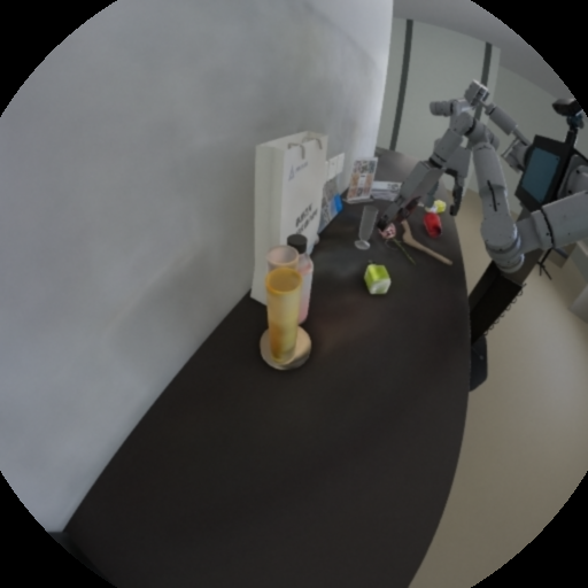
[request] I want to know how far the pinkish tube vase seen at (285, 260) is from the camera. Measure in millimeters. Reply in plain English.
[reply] The estimated depth of the pinkish tube vase seen at (285, 260) from the camera is 385 millimetres.
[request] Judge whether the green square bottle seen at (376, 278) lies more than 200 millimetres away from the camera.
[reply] yes
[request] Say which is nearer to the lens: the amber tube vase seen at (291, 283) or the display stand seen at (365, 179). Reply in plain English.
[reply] Between the amber tube vase seen at (291, 283) and the display stand seen at (365, 179), the one closer to the camera is the amber tube vase.
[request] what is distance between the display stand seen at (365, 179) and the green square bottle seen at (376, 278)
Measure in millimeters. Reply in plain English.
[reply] The direct distance between the display stand seen at (365, 179) and the green square bottle seen at (376, 278) works out to 627 millimetres.
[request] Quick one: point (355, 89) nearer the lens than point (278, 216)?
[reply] no
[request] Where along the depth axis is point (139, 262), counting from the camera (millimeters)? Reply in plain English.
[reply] The scene depth at point (139, 262) is 275 millimetres.
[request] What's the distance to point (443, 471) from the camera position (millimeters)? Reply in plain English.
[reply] The z-distance from the camera to point (443, 471) is 300 millimetres.
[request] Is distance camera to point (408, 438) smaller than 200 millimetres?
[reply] no
